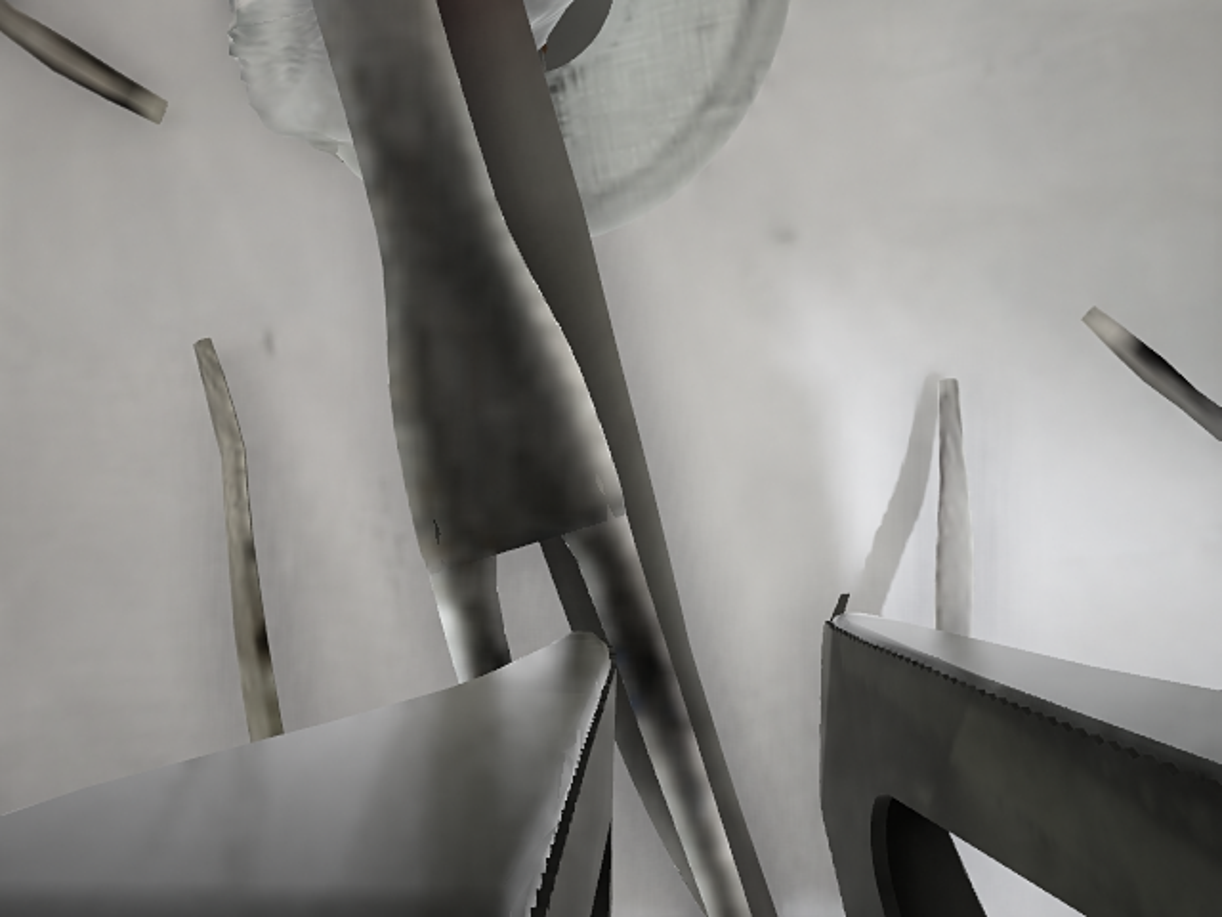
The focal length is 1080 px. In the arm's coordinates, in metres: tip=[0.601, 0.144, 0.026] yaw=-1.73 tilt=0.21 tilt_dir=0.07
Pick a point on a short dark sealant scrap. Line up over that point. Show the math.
Short dark sealant scrap: pixel (1137, 350)
Where the gripper would land: (702, 617)
Gap right in the picture ≈ 0.043 m
Gap up in the picture ≈ 0.029 m
Picture right, in the arm's axes = (cos(yaw), sin(yaw)) = (cos(-1.73), sin(-1.73)) = (-0.159, -0.987)
Picture up, in the arm's axes = (-sin(yaw), cos(yaw)) = (0.987, -0.159)
Move = gap right × picture right + gap up × picture up = 0.043 × (-0.159, -0.987) + 0.029 × (0.987, -0.159) = (0.022, -0.047) m
Target = tip + move = (0.601, 0.144) + (0.022, -0.047) = (0.623, 0.097) m
Distance to move = √(0.022² + (-0.047)²) = 0.052 m
Lined up before the move (within 0.02 m)? 0.052 ≥ 0.02, so no
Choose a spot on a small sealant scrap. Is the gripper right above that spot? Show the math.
Small sealant scrap: pixel (92, 75)
Where the gripper would land: (702, 617)
Gap right in the picture ≈ -0.067 m
Gap up in the picture ≈ 0.059 m
Picture right, in the arm's axes = (cos(yaw), sin(yaw)) = (cos(-1.73), sin(-1.73)) = (-0.159, -0.987)
Picture up, in the arm's axes = (-sin(yaw), cos(yaw)) = (0.987, -0.159)
Move = gap right × picture right + gap up × picture up = -0.067 × (-0.159, -0.987) + 0.059 × (0.987, -0.159) = (0.069, 0.057) m
Target = tip + move = (0.601, 0.144) + (0.069, 0.057) = (0.670, 0.201) m
Distance to move = √(0.069² + 0.057²) = 0.089 m
Lined up (within 0.02 m)? 0.089 ≥ 0.02, so no
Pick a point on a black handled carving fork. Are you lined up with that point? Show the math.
Black handled carving fork: pixel (457, 411)
Where the gripper would land: (702, 617)
Gap right in the picture ≈ -0.022 m
Gap up in the picture ≈ 0.024 m
Picture right, in the arm's axes = (cos(yaw), sin(yaw)) = (cos(-1.73), sin(-1.73)) = (-0.159, -0.987)
Picture up, in the arm's axes = (-sin(yaw), cos(yaw)) = (0.987, -0.159)
Move = gap right × picture right + gap up × picture up = -0.022 × (-0.159, -0.987) + 0.024 × (0.987, -0.159) = (0.027, 0.018) m
Target = tip + move = (0.601, 0.144) + (0.027, 0.018) = (0.628, 0.162) m
Distance to move = √(0.027² + 0.018²) = 0.032 m
Lined up (within 0.02 m)? 0.032 ≥ 0.02, so no
